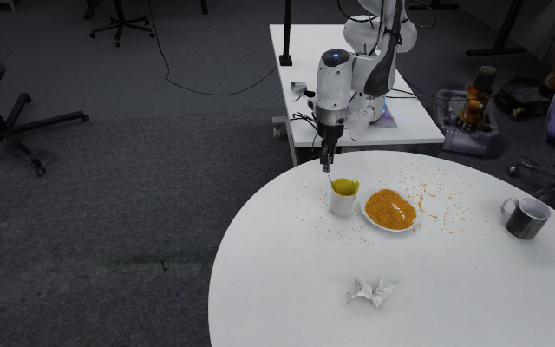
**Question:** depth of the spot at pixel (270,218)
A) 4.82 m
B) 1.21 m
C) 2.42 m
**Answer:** B

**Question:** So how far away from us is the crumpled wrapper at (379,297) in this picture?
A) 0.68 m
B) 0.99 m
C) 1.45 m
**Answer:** B

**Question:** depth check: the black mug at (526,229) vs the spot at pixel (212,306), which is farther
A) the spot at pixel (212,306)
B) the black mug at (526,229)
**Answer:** B

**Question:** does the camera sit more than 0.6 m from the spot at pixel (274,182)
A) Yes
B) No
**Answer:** A

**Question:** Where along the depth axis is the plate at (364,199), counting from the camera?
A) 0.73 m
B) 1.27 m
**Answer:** B

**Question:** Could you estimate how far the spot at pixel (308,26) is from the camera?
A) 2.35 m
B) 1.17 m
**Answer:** A

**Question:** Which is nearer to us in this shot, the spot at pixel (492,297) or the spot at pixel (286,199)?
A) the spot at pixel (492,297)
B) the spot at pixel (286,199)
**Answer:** A

